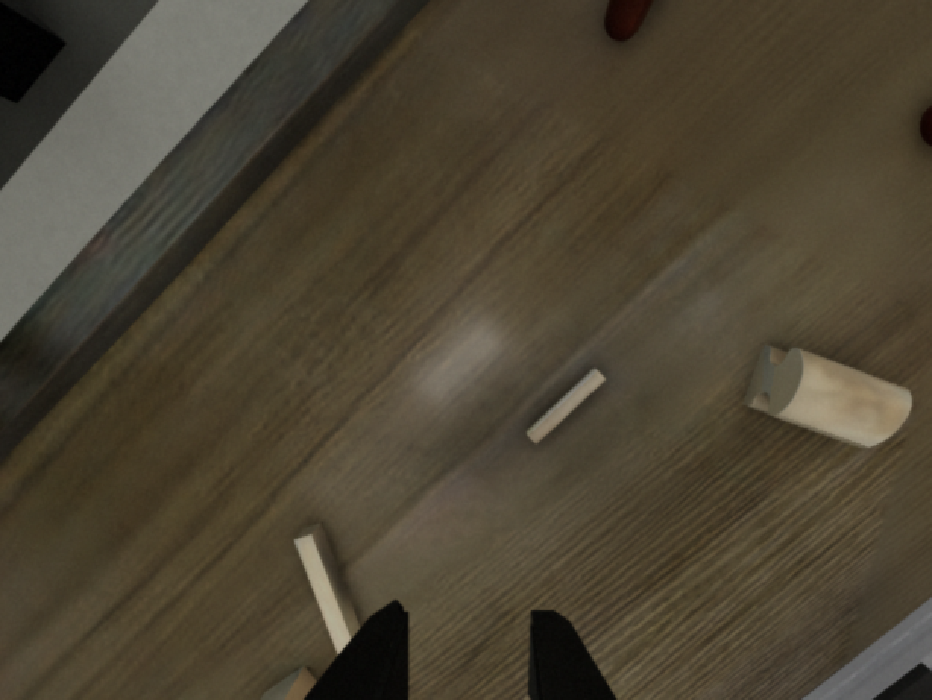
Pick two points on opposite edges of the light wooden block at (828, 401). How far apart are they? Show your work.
Physical span ~ 3.2 cm
Edge pixels: (817, 432), (842, 364)
Apparent span = sqrt((842 - 817)**2 + (432 - 364)**2) = 72 px
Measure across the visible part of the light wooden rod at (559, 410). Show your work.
Physical span ~ 4.8 cm
Edge pixels: (530, 438), (599, 373)
Apparent span = sqrt((599 - 530)**2 + (438 - 373)**2) = 95 px
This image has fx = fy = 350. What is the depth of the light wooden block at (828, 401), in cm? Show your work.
Depth = focal length * physical span / apparent span = 350 * 3.2 / 72 = 15.6 cm
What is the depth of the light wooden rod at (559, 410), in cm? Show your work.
Depth = focal length * physical span / apparent span = 350 * 4.8 / 95 = 17.7 cm
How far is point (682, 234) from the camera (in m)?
0.173
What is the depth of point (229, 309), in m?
0.179
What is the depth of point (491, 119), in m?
0.169
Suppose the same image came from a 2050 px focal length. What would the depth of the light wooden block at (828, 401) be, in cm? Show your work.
Depth = focal length * physical span / apparent span = 2050 * 3.2 / 72 = 91.1 cm
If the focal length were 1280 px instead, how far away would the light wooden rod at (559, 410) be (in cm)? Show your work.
Depth = focal length * physical span / apparent span = 1280 * 4.8 / 95 = 64.7 cm
